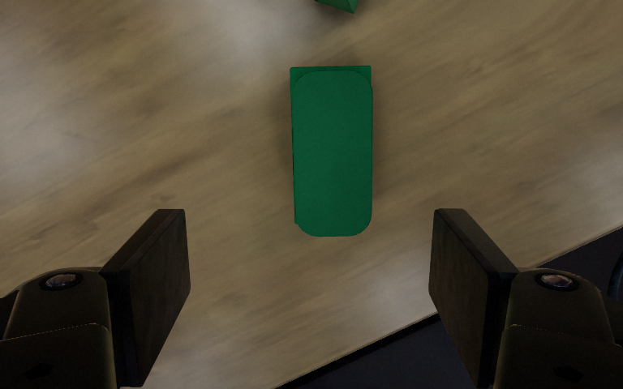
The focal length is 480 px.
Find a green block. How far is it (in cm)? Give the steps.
Location: (346, 105)
Edge pixels: (330, 66), (334, 236)
Size in the image = sqrt((334 - 330)**2 + (236 - 66)**2) = 170 px
True size ~ 6.1 cm
Depth = focal length * true size / size in the image = 480 * 6.1 / 170 = 17.2 cm
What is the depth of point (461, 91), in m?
0.22
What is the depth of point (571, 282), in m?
0.07
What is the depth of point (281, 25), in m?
0.22
